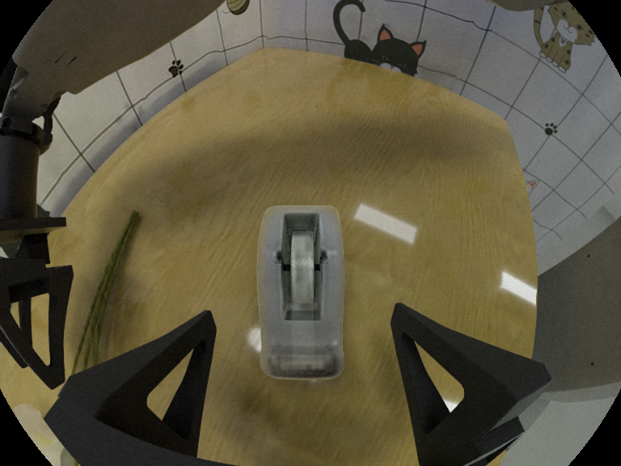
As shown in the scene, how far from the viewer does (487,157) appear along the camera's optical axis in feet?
0.90

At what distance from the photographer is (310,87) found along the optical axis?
343 mm

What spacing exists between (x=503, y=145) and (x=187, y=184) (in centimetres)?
48.2

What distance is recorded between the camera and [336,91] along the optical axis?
33.7cm

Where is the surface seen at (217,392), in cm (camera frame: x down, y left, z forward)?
(11.5, 6.7, 13.6)

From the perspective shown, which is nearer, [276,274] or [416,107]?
[276,274]

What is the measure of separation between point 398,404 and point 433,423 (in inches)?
3.27

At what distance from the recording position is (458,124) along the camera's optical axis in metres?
0.31

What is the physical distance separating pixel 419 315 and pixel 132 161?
1.188 feet

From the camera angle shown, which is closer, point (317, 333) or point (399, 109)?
point (317, 333)

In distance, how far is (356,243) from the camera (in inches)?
7.87

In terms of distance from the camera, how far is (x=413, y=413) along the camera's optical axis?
0.245 ft

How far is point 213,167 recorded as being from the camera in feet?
0.80

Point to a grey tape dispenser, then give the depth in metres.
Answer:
(308, 262), 0.125 metres

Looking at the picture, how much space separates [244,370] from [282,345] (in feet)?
0.14

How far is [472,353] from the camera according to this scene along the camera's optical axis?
2.06 inches

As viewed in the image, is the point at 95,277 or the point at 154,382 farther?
the point at 95,277

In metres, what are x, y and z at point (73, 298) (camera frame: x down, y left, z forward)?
(0.069, 0.252, 0.159)
